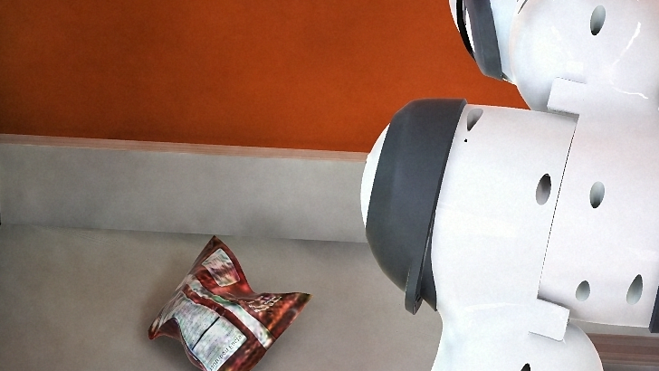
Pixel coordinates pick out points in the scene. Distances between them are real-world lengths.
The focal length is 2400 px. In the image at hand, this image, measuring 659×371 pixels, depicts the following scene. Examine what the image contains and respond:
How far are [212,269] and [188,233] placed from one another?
5.81 inches

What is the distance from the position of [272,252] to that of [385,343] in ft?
0.583

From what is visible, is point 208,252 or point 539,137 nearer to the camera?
point 539,137

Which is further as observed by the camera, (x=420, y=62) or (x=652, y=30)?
(x=420, y=62)

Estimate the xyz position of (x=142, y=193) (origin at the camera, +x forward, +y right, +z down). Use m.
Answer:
(2.421, -0.189, 0.008)

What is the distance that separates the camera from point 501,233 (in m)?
1.292

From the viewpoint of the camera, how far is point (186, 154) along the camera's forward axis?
7.832 ft

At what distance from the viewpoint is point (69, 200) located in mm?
2435

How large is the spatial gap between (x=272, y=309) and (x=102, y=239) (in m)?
0.249

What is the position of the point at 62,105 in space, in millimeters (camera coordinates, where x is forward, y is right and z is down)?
(2385, -265, -80)

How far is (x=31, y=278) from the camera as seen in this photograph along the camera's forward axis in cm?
239.0

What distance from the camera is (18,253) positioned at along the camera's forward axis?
2.421 metres

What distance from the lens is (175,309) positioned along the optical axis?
7.437 feet

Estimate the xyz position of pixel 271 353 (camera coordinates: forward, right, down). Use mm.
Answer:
(2301, -56, 161)

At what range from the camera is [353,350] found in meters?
2.304

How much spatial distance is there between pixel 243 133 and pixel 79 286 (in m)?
0.223

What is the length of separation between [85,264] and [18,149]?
0.437 ft

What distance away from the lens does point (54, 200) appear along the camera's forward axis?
7.993 ft

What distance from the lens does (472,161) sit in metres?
1.298

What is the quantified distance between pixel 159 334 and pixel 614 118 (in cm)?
103.3

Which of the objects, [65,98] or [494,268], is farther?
[65,98]
